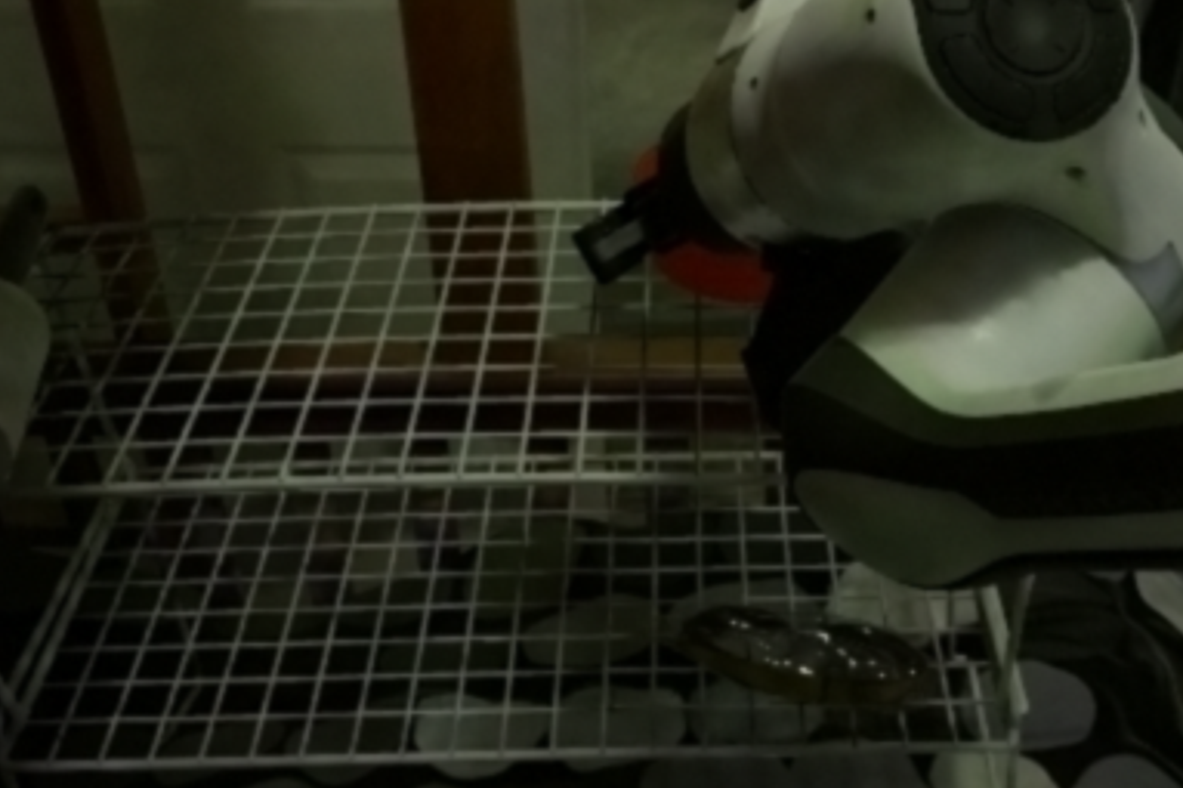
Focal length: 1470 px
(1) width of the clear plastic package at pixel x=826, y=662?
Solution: Looks like 4.9 cm.
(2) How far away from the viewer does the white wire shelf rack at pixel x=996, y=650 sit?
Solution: Estimated at 80.5 cm.
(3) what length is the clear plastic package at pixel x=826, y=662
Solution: I'd put the clear plastic package at pixel x=826, y=662 at 16.8 cm.
